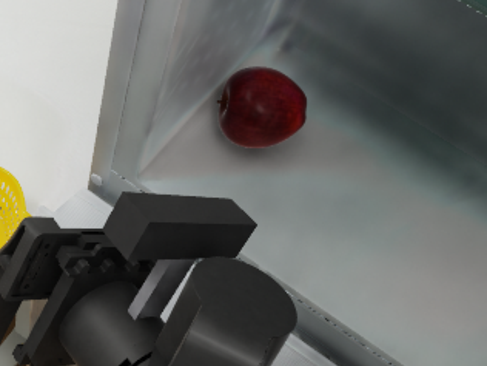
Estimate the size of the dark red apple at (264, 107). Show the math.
Real span ≈ 7.5 cm
Edge pixels: (219, 107), (306, 107)
Span in pixels = 306 - 219 = 87 px
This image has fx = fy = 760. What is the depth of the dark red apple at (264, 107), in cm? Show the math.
Distance = focal length · real span / span in pixels = 760 · 7.5 / 87 = 65.5 cm
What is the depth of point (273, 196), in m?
0.66
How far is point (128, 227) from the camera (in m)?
0.38
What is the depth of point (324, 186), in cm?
67.0
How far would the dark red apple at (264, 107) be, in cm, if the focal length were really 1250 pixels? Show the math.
Distance = focal length · real span / span in pixels = 1250 · 7.5 / 87 = 107.8 cm
